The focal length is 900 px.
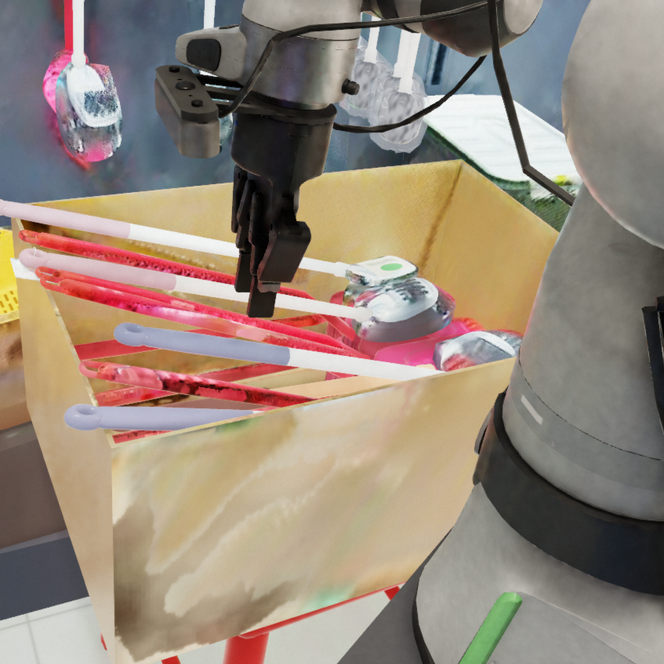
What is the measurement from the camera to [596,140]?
0.256 m

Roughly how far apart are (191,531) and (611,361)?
1.529ft

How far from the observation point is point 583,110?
0.257 metres

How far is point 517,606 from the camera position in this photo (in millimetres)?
420

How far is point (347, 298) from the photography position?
112.9 cm

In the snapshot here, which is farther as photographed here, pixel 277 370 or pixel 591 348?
pixel 277 370

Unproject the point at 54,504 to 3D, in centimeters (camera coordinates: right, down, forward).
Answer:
(-39.9, 24.8, 128.5)

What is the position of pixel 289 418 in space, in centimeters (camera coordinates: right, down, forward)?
(-3.4, 6.8, 71.4)

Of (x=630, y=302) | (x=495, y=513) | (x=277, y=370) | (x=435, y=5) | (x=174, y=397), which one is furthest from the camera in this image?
(x=174, y=397)

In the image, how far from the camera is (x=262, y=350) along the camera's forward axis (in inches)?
30.83

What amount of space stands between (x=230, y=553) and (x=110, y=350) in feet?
1.049

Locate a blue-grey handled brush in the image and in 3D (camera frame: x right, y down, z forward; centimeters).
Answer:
[125, 331], at (-16.8, -0.1, 72.8)

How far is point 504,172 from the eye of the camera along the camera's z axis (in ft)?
4.492

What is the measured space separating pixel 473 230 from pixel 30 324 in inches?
22.13

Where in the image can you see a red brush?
(157,383)

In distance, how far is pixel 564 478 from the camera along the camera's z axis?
0.394m

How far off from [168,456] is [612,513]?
14.87 inches

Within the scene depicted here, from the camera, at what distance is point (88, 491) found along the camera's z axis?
30.20 inches

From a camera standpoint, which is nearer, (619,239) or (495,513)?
(619,239)
